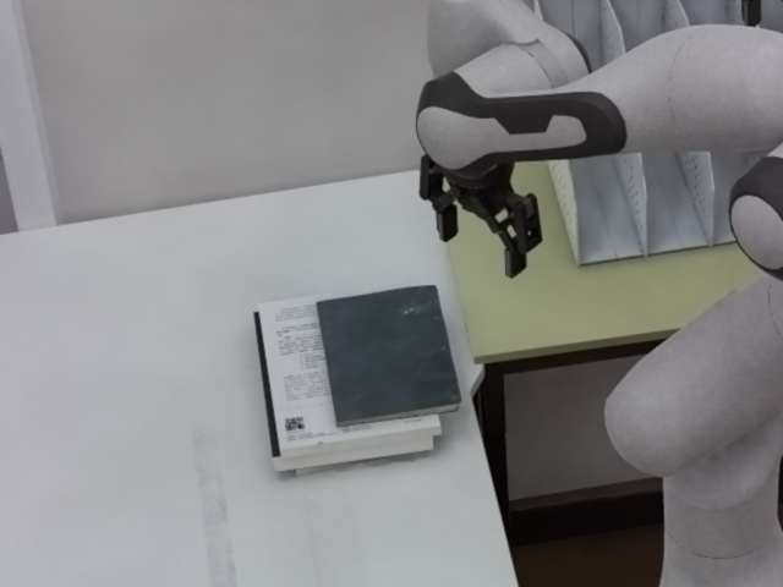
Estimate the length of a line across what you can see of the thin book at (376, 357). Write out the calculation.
Actual size ≈ 14.4 cm
Endpoints: (326, 366), (449, 345)
Size in the image = √((449 - 326)² + (366 - 345)²) = 125 px
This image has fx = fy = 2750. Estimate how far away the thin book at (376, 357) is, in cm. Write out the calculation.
Distance = focal length × actual size / size in the image = 2750 × 14.4 / 125 = 316.8 cm
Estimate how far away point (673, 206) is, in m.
3.405
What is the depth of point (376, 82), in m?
3.447
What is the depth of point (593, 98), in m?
2.396
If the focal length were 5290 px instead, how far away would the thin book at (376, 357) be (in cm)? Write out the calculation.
Distance = focal length × actual size / size in the image = 5290 × 14.4 / 125 = 609.4 cm
